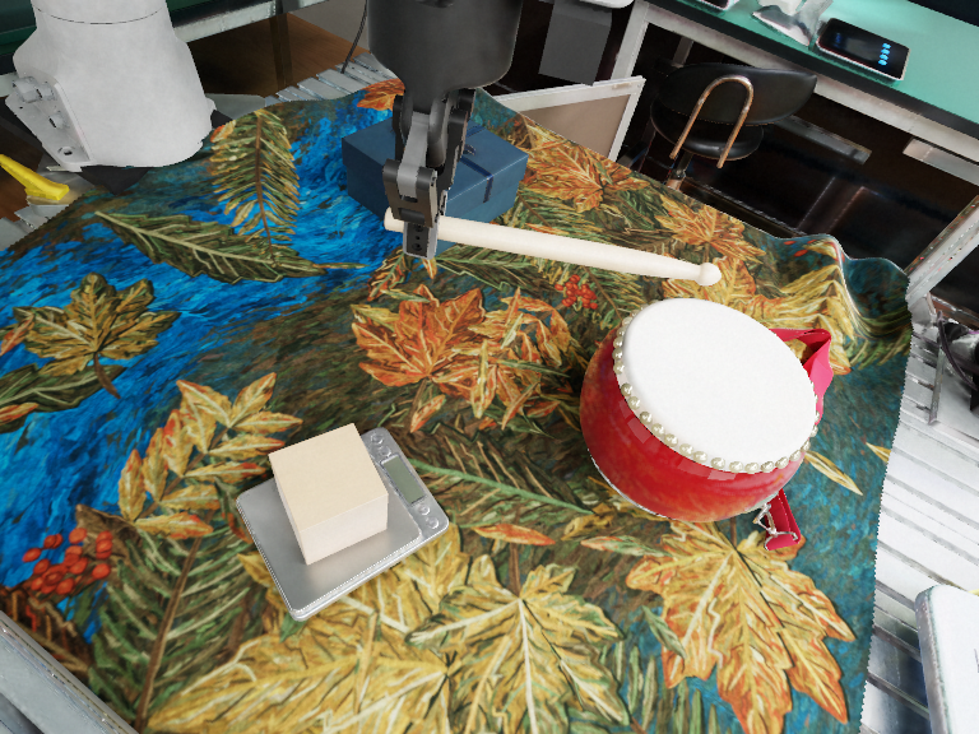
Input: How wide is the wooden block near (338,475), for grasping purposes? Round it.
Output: Approximately 6 cm
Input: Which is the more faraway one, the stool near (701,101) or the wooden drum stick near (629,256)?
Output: The stool
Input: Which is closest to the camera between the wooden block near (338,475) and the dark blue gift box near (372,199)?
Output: The wooden block
